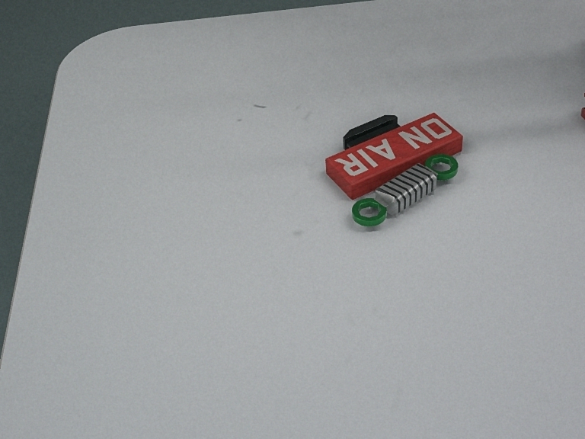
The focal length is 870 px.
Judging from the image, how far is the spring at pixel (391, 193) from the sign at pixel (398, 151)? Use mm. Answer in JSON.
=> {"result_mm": 36}
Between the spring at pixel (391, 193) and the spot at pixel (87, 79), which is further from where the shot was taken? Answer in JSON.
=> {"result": "spot at pixel (87, 79)"}
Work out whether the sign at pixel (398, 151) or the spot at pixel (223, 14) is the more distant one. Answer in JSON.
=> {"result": "spot at pixel (223, 14)"}
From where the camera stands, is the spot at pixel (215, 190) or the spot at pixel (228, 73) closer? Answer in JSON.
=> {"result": "spot at pixel (215, 190)"}
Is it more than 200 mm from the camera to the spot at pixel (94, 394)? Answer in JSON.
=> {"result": true}
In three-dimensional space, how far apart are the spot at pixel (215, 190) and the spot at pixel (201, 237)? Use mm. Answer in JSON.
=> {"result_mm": 37}
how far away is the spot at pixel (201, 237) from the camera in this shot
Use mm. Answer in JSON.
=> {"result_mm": 458}
